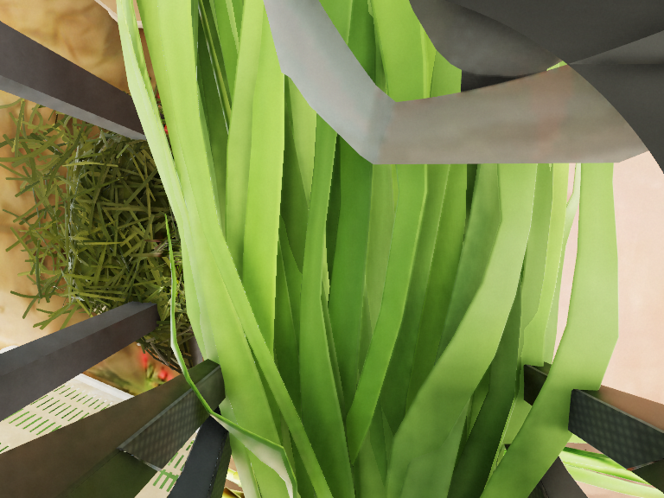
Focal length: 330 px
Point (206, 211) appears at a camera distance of 7.2 cm.
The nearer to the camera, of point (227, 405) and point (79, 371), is point (227, 405).
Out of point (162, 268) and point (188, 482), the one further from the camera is point (162, 268).
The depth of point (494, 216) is 7.4 cm.
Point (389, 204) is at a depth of 7.6 cm.
